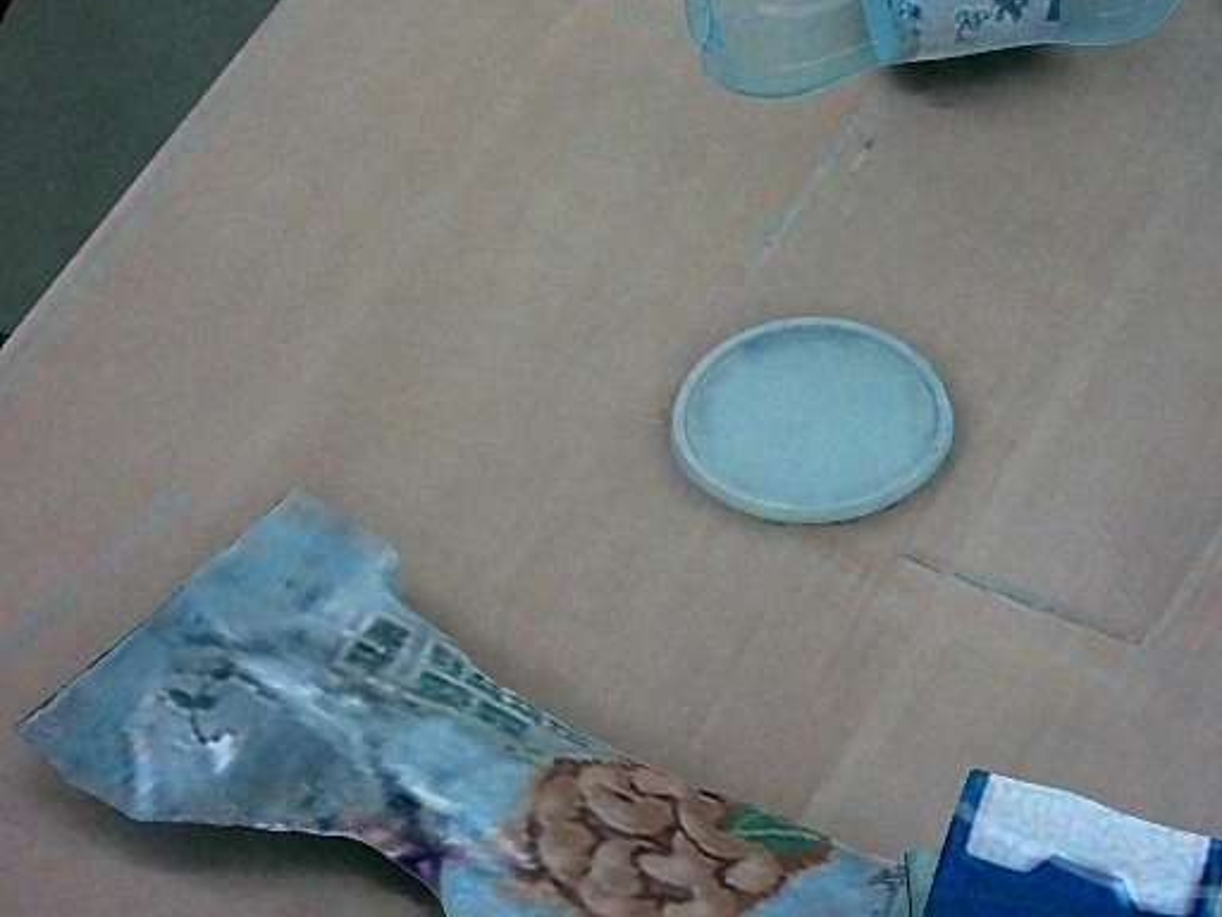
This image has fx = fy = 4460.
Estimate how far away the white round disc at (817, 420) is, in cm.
117.5
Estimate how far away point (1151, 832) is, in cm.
76.4
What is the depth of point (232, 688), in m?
1.084
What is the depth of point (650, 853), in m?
1.033
